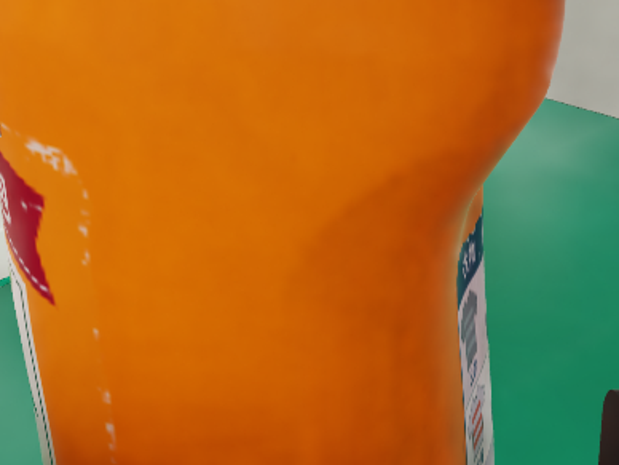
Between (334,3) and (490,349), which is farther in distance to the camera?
(490,349)

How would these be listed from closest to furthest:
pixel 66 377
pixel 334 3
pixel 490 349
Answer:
pixel 334 3, pixel 66 377, pixel 490 349

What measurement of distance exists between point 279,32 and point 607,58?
1699 mm

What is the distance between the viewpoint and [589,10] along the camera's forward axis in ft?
5.58

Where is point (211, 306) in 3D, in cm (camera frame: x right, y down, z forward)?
(-1.0, 0.8, 11.2)

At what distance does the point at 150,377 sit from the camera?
117mm

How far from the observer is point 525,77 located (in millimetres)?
111

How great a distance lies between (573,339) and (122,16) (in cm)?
52.3

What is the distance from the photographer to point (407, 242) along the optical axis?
11.2 centimetres

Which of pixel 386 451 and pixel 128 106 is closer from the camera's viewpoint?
pixel 128 106

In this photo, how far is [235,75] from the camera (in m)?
0.10

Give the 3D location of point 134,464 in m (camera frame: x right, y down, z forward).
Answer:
(-0.020, 0.026, 0.123)

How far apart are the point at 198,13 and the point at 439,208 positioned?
3.2 centimetres

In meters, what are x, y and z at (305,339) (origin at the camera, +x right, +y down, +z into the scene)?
(0.000, 0.011, 0.113)

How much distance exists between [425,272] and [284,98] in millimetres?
28

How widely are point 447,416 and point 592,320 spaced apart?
496 millimetres

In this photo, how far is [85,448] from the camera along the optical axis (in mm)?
126

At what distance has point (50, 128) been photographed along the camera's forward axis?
4.27 inches

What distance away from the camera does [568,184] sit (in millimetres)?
767

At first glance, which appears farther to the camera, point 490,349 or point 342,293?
point 490,349

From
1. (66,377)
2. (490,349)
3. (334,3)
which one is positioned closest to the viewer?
(334,3)

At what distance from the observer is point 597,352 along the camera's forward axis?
579 mm
